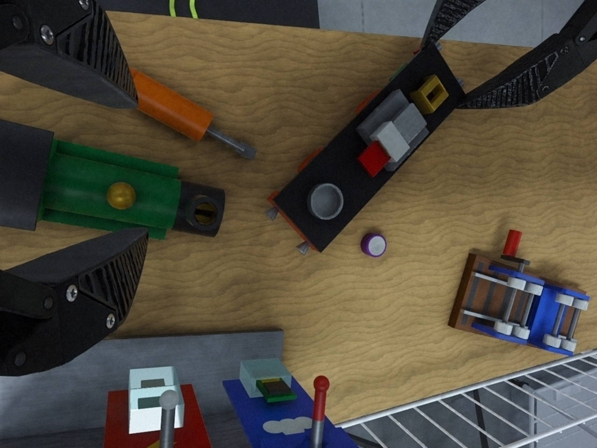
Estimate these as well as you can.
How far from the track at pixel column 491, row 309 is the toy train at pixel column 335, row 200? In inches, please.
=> approx. 7.9 in
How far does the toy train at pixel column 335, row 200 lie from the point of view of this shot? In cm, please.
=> approx. 27.6 cm
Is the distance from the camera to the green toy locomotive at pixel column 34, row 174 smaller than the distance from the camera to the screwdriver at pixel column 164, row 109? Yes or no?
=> yes
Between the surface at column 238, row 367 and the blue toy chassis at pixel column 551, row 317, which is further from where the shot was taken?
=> the blue toy chassis at pixel column 551, row 317
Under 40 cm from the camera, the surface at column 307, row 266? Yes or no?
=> yes
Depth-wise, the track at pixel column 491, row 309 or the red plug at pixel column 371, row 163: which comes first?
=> the red plug
